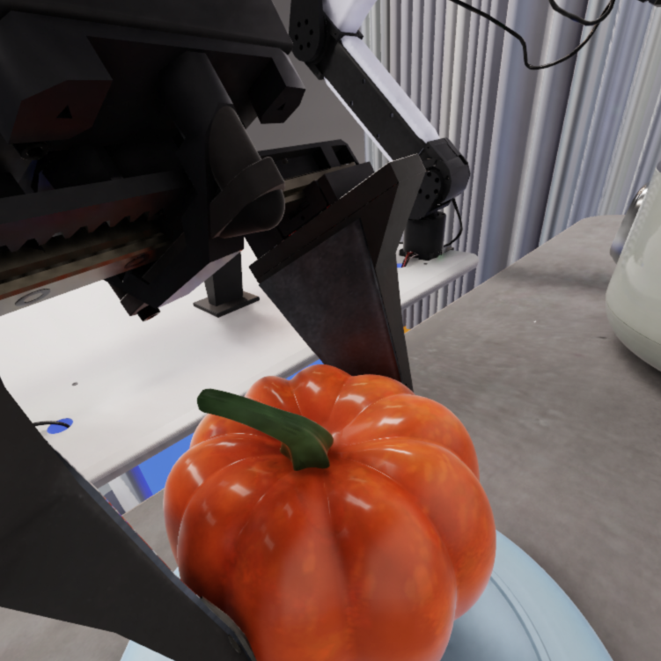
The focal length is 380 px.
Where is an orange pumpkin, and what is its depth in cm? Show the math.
Pixel: (370, 493)
Edge pixels: (178, 569), (487, 497)
Span in the image = √((487 − 178)² + (569 − 497)²) = 317 px
True span ≈ 6.1 cm
Distance from the camera = focal length × true span ÷ span in the image = 380 × 6.1 ÷ 317 = 7.3 cm
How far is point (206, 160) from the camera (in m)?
0.061
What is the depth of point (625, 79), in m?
1.068
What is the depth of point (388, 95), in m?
0.505
